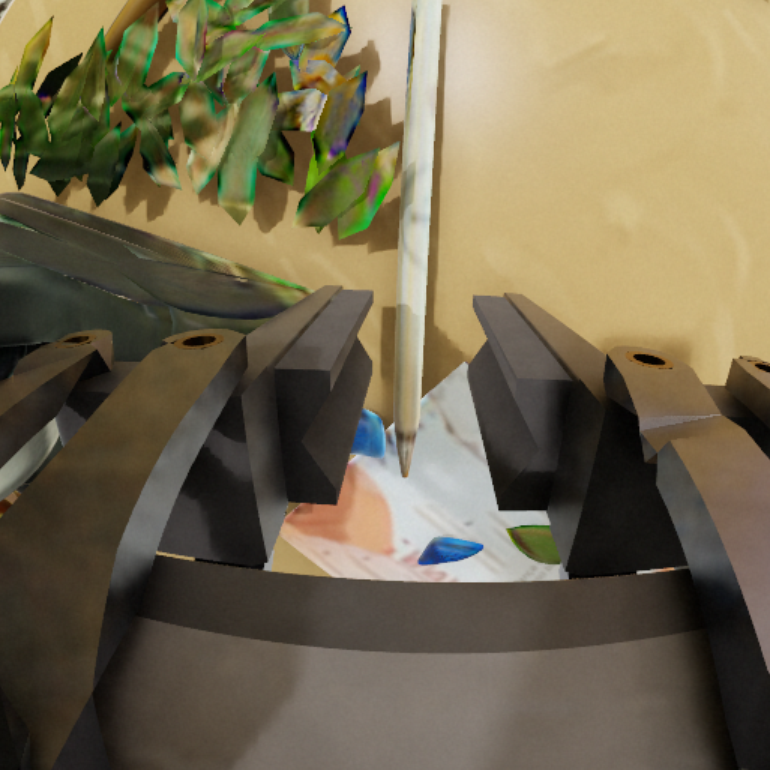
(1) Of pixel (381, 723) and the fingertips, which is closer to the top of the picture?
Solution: The fingertips
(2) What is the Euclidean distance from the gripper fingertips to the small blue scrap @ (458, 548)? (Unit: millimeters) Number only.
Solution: 82
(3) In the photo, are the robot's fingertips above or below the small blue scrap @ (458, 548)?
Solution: Above
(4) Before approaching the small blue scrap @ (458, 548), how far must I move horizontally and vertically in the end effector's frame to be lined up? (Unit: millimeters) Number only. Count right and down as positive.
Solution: [12, 79]
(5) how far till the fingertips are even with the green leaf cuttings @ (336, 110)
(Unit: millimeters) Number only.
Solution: 9
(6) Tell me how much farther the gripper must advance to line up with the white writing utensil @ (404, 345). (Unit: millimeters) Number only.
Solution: 17
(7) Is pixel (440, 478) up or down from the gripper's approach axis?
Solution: down
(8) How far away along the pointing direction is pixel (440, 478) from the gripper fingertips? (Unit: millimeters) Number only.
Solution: 23
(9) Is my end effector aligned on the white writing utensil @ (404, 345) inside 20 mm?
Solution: Yes
